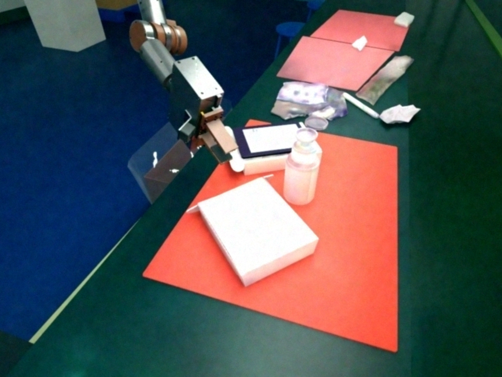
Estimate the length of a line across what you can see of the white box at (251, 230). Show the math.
Physical span ≈ 13.7 cm
Edge pixels: (222, 251), (288, 204)
Apparent span = sqrt((288 - 222)^2 + (251 - 204)^2) = 81 px
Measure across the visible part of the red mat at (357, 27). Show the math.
Physical span ≈ 37.5 cm
Edge pixels: (325, 22), (405, 35)
Apparent span = sqrt((405 - 325)^2 + (35 - 22)^2) = 81 px
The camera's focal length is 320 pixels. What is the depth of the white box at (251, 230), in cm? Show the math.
Depth = focal length * physical span / apparent span = 320 * 13.7 / 81 = 54.1 cm
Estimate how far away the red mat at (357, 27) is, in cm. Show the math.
Depth = focal length * physical span / apparent span = 320 * 37.5 / 81 = 148.1 cm
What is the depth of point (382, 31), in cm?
147.7
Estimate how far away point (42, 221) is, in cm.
156.3
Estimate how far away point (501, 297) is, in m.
0.478
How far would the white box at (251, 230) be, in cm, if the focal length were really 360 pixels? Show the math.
Depth = focal length * physical span / apparent span = 360 * 13.7 / 81 = 60.9 cm
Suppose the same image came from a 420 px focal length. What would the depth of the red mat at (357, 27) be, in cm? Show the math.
Depth = focal length * physical span / apparent span = 420 * 37.5 / 81 = 194.4 cm
